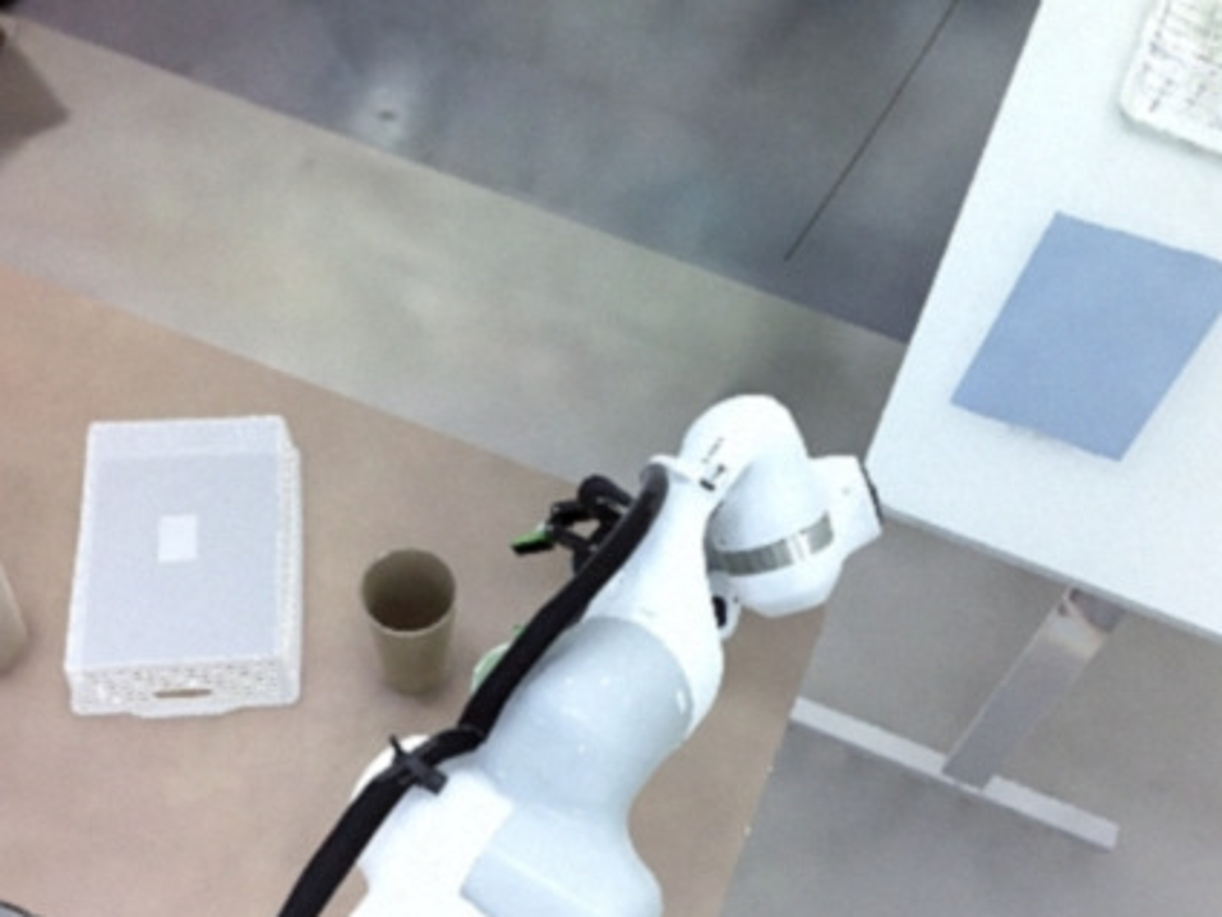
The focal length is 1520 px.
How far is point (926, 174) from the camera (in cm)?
310.5
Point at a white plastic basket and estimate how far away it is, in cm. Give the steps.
Position in the image: (177, 500)
Edges: (183, 418), (183, 714)
Span in the image = 714 - 418 = 296 px
Physical span ≈ 29.2 cm
Distance = focal length · physical span / span in the image = 1520 · 29.2 / 296 = 149.9 cm
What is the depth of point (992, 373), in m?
1.720
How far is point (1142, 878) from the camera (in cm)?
235.3
